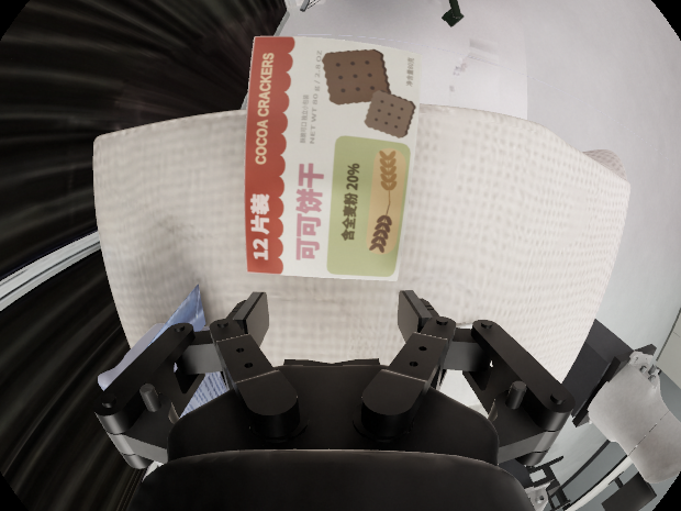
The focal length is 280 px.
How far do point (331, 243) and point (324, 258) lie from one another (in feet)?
0.035

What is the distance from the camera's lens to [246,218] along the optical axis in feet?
0.517

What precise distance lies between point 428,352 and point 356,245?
0.097m

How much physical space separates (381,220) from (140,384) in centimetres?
14.3

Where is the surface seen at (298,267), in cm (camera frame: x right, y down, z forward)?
(-2.6, 0.7, 17.0)

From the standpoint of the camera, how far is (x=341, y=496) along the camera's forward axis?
19mm

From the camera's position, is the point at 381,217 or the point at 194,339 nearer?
the point at 194,339

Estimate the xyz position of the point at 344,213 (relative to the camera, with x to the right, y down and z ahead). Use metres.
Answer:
(0.002, -0.024, 0.159)

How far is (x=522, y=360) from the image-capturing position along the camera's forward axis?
7.3cm

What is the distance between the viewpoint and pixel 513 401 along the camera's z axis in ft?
0.203

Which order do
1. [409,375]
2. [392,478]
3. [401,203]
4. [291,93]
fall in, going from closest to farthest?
[392,478], [409,375], [291,93], [401,203]

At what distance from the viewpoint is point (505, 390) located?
7.2 centimetres

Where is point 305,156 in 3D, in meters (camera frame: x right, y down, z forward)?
(-0.019, -0.055, 0.147)

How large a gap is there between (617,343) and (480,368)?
0.600 meters

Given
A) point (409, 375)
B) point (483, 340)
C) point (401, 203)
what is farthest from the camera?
point (401, 203)

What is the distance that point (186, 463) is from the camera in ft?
0.078

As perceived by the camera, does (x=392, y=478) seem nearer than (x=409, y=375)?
Yes

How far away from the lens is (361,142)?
146mm

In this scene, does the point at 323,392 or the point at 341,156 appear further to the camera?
the point at 341,156

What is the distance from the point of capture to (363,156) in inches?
5.85

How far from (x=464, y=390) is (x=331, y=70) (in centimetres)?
33.0

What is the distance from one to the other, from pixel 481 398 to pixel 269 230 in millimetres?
140

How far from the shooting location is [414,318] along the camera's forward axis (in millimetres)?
118
